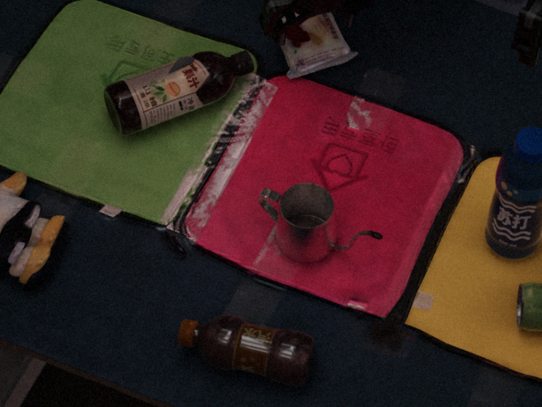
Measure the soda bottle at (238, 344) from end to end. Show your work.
True size ≈ 14.0 cm
Opposite edges: (194, 334), (311, 362)
Size in pixels = √((311 − 194)² + (362 − 334)²) = 120 px
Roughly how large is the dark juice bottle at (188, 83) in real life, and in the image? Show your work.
True size ≈ 17.5 cm
Opposite edges: (108, 113), (237, 65)
Size in pixels = √((237 − 108)² + (113 − 65)²) = 138 px
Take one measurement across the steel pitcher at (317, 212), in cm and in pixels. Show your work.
True size ≈ 9.0 cm
Opposite edges: (307, 182), (331, 250)
Size in pixels = √((331 − 307)² + (250 − 182)²) = 72 px
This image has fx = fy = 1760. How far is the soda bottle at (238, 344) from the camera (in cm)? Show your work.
Distance = focal length × true size / size in pixels = 1760 × 14.0 / 120 = 205.3 cm
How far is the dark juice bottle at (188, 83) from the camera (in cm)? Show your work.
Distance = focal length × true size / size in pixels = 1760 × 17.5 / 138 = 223.2 cm
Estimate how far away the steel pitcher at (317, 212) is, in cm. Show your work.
Distance = focal length × true size / size in pixels = 1760 × 9.0 / 72 = 220.0 cm
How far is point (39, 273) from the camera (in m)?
2.102
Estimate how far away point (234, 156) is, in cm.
222.6
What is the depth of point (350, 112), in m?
2.266
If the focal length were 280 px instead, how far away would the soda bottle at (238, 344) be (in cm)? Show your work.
Distance = focal length × true size / size in pixels = 280 × 14.0 / 120 = 32.7 cm
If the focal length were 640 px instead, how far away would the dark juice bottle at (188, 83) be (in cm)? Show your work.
Distance = focal length × true size / size in pixels = 640 × 17.5 / 138 = 81.2 cm
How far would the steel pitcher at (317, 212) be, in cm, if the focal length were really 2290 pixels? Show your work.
Distance = focal length × true size / size in pixels = 2290 × 9.0 / 72 = 286.2 cm
